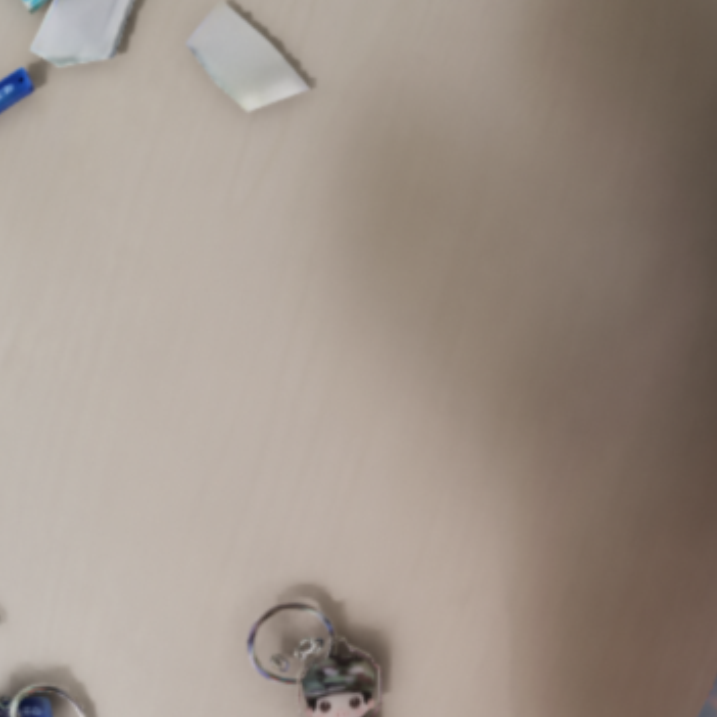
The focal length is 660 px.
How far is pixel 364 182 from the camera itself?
17.4 cm

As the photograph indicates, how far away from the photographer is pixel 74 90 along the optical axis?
17.2 centimetres

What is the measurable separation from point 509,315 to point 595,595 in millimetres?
85

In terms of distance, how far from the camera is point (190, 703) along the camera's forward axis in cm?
17.2

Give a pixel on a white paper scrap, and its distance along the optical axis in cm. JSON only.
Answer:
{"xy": [248, 64], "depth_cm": 17.1}

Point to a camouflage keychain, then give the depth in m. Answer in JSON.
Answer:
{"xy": [340, 687], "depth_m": 0.167}

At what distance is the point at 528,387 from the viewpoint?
17.5cm

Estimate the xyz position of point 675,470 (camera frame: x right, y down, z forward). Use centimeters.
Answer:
(9.2, 3.2, 17.6)

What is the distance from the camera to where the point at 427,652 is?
6.84 inches

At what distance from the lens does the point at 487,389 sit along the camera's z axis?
6.86 inches

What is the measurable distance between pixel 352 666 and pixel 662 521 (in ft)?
0.322

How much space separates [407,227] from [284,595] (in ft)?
0.345

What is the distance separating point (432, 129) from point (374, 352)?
63 millimetres

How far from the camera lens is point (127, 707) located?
0.562 feet

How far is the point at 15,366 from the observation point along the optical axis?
0.171 metres

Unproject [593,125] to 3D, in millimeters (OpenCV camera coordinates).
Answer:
(68, -67, 176)
